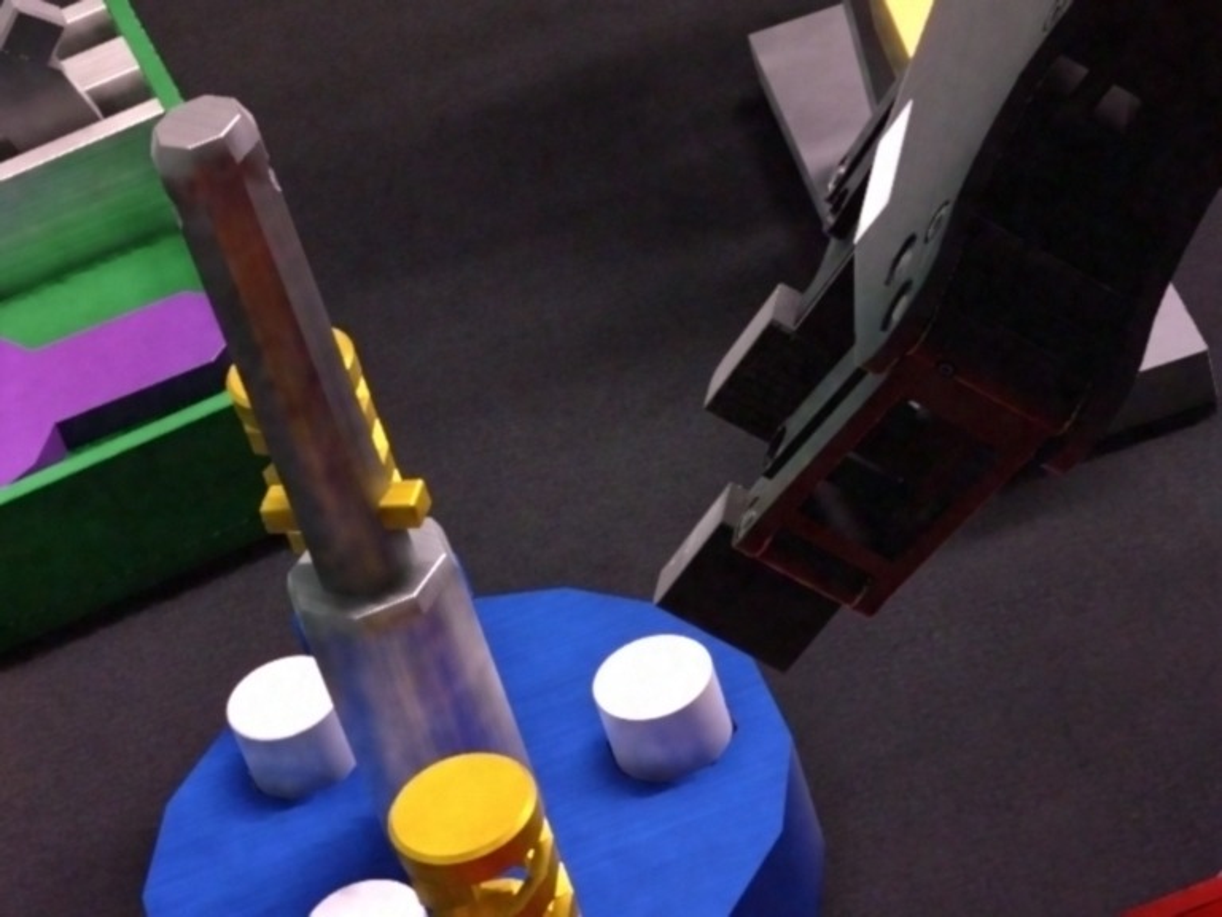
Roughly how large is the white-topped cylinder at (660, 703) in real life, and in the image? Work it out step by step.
Physical span ≈ 2.2 cm
Endpoints: (639, 640), (685, 776)
Span in pixels = sqrt((685 - 639)^2 + (776 - 640)^2) = 144 px
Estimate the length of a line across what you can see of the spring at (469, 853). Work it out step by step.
Physical span ≈ 1.9 cm
Endpoints: (407, 875), (547, 826)
Span in pixels = sqrt((547 - 407)^2 + (875 - 826)^2) = 148 px
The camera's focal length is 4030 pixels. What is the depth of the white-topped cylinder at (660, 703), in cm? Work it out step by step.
Distance from the camera = focal length * physical span / span in pixels = 4030 * 2.2 / 144 = 61.6 cm
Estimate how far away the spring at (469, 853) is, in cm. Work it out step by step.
Distance from the camera = focal length * physical span / span in pixels = 4030 * 1.9 / 148 = 51.7 cm
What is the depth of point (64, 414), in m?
0.70
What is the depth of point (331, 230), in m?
0.77
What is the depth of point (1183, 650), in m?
0.62
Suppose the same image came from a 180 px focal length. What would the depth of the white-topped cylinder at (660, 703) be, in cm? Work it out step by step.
Distance from the camera = focal length * physical span / span in pixels = 180 * 2.2 / 144 = 2.8 cm
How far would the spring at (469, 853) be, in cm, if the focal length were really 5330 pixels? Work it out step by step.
Distance from the camera = focal length * physical span / span in pixels = 5330 * 1.9 / 148 = 68.4 cm
